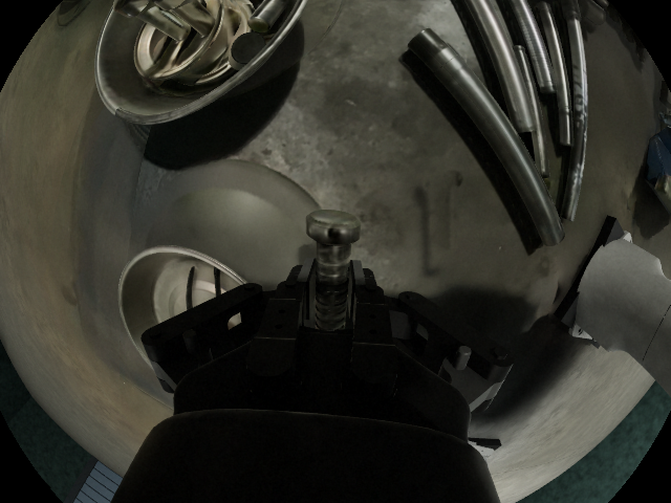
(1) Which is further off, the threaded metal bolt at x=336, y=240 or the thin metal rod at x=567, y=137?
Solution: The thin metal rod is the farther one.
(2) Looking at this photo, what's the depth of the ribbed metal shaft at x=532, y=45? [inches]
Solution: Approximately 5.9 in.
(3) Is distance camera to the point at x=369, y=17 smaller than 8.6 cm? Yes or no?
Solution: no
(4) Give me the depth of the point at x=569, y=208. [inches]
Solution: It's roughly 8.0 in from the lens.
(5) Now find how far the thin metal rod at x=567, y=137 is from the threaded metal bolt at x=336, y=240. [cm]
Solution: I'd say 28.8 cm.
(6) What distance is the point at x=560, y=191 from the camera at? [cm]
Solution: I'd estimate 21.5 cm.
